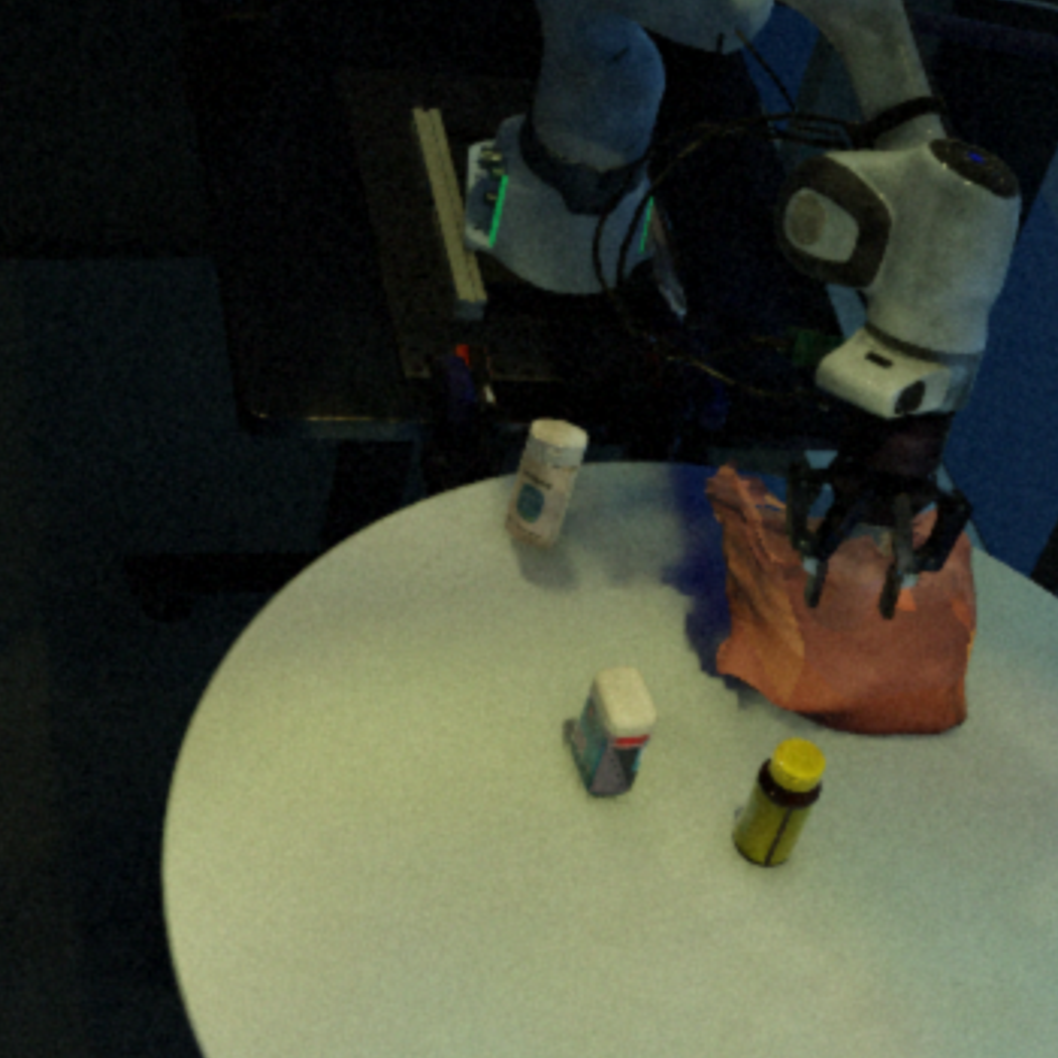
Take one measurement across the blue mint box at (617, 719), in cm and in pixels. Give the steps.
Actual span ≈ 10.6 cm
Opposite edges: (590, 794), (636, 668)
Span in pixels = √((636 − 590)² + (794 − 668)²) = 134 px
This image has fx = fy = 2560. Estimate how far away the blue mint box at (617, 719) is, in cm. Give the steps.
Distance = focal length × actual span ÷ span in pixels = 2560 × 10.6 ÷ 134 = 202.5 cm
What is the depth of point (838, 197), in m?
1.79
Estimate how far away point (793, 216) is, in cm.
182.3
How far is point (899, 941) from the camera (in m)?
1.96
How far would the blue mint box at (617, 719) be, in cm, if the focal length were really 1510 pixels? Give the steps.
Distance = focal length × actual span ÷ span in pixels = 1510 × 10.6 ÷ 134 = 119.4 cm
